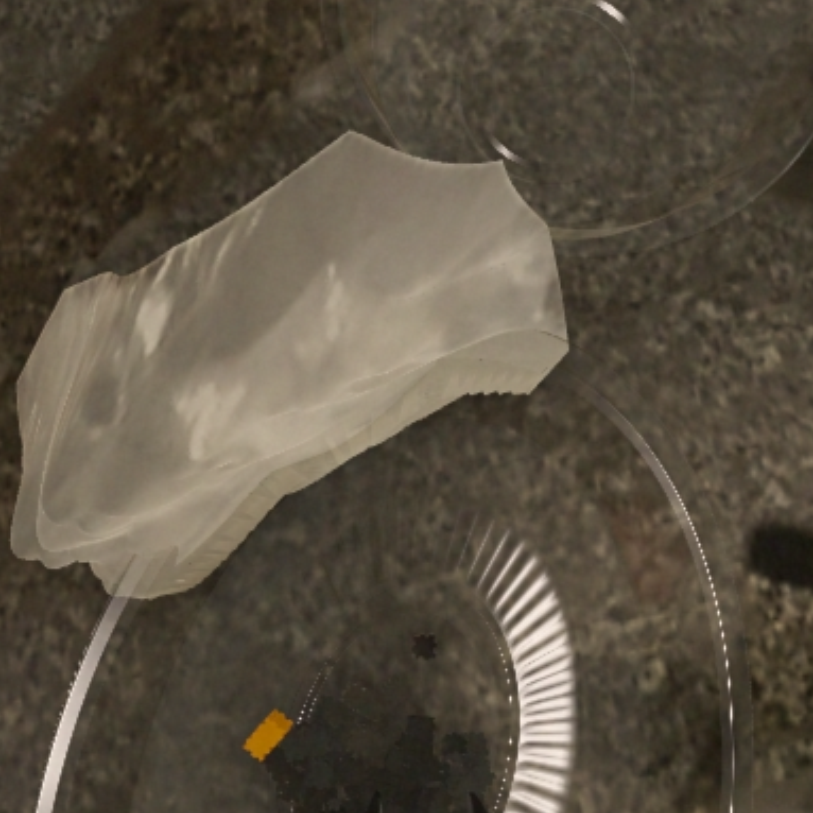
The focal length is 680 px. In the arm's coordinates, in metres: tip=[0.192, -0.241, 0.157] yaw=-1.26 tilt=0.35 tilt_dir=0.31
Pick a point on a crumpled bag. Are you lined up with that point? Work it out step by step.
Crumpled bag: pixel (436, 262)
Going straight down, the gripper lands at: (417, 734)
Offset right in the image: about 0.003 m
Offset up in the image: about 0.121 m
Image right, in the arm's axes = (cos(yaw), sin(yaw)) = (cos(-1.26), sin(-1.26)) = (0.306, -0.952)
Image up, in the arm's axes = (-sin(yaw), cos(yaw)) = (0.952, 0.306)
Move = offset right * image right + offset up * image up = 0.003 * (0.306, -0.952) + 0.121 * (0.952, 0.306) = (0.116, 0.034) m
Goal = tip + move = (0.192, -0.241) + (0.116, 0.034) = (0.308, -0.207) m
Distance to move = sqrt(0.116^2 + 0.034^2) = 0.121 m
Lined up (within 0.02 m)? 0.121 >= 0.02, so no
